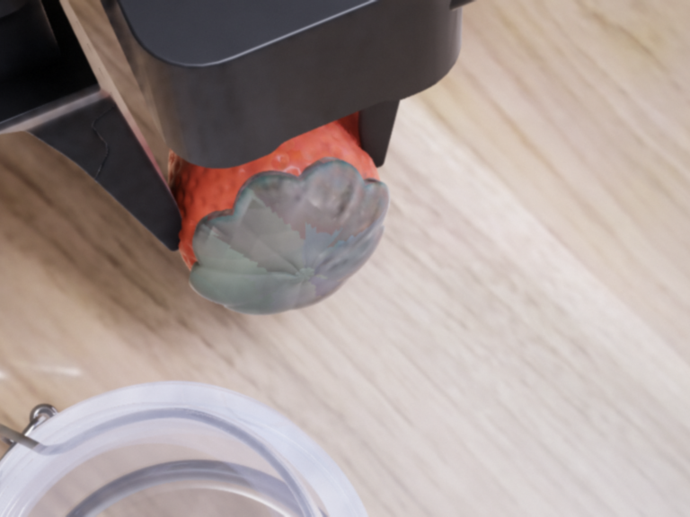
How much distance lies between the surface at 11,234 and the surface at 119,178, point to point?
108 millimeters.
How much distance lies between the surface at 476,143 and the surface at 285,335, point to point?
65 millimeters.
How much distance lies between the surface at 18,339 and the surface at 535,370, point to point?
120 millimeters.
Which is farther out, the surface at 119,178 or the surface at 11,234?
The surface at 11,234.
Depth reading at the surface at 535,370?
470 millimeters.
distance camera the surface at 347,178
388 millimeters.
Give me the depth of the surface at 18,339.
470 millimeters.
